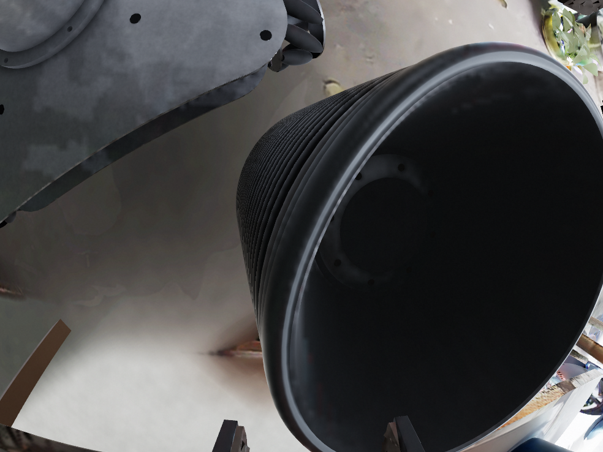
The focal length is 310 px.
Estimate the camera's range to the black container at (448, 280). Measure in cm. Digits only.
32.9
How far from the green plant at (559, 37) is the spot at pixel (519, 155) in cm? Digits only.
100.2
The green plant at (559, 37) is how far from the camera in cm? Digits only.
65.9
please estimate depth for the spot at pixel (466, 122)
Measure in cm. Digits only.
21.4
